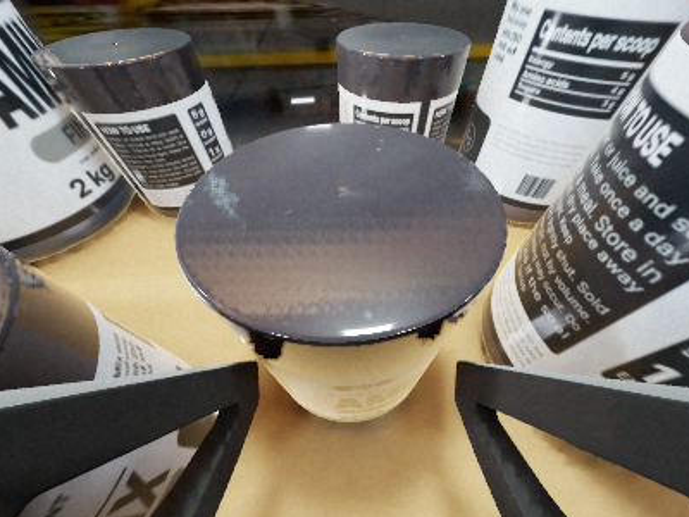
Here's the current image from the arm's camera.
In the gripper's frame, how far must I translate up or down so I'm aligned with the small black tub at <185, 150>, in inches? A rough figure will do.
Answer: Move 4 in up.
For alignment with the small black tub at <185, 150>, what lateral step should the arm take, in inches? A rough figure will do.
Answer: About 5 in left, I think.
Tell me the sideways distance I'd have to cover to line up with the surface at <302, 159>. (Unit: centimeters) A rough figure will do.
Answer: Just about 2 cm left.
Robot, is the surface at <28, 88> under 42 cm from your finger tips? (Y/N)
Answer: Y
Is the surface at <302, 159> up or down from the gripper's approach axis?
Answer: It's up.
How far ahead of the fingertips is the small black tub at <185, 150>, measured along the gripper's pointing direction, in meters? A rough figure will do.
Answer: Something like 0.12 m.
